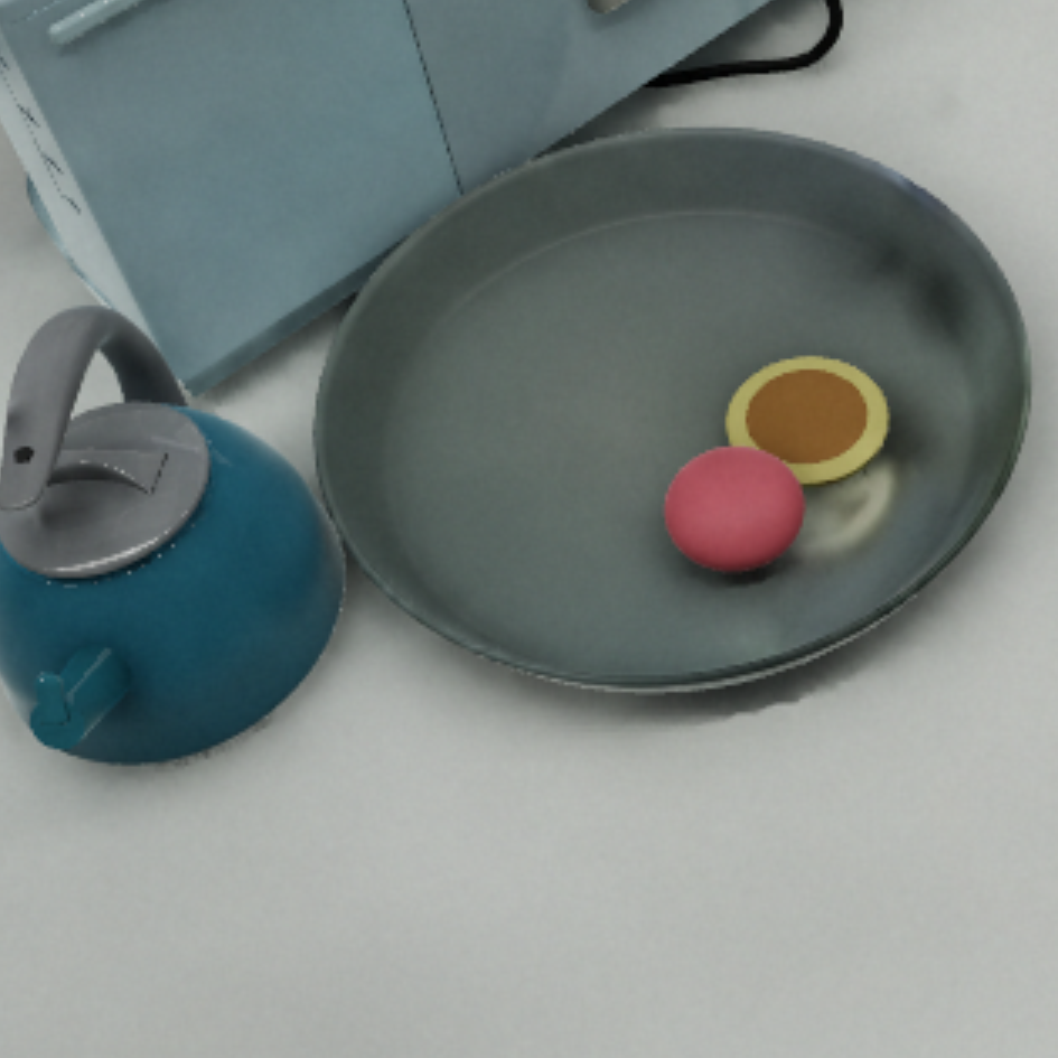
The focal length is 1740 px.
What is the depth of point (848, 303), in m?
0.668
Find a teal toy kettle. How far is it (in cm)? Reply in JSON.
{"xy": [109, 643], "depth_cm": 54.4}
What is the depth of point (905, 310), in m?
0.661
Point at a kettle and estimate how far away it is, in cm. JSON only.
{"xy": [122, 515], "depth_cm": 54.4}
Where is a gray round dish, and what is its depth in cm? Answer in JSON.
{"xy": [502, 424], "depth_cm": 65.1}
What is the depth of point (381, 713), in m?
0.578
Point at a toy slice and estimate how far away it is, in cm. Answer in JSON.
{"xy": [797, 398], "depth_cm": 63.0}
